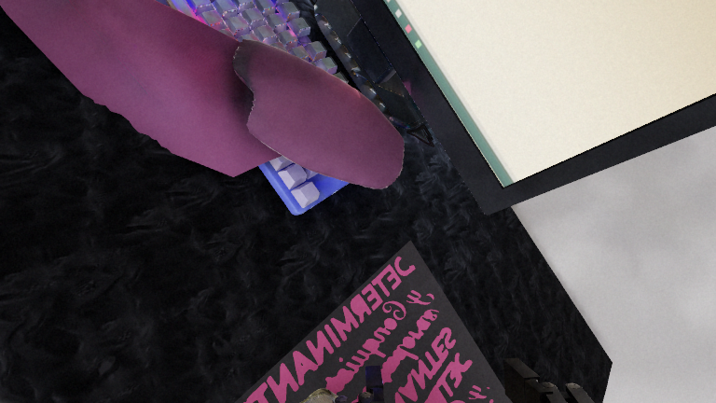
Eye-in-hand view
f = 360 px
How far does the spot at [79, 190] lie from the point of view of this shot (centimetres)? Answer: about 23.7 cm
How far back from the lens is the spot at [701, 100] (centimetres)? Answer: about 22.4 cm
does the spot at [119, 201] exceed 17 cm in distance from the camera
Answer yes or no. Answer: yes
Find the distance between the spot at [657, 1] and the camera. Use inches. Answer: about 8.6 in
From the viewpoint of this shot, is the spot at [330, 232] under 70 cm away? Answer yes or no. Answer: yes
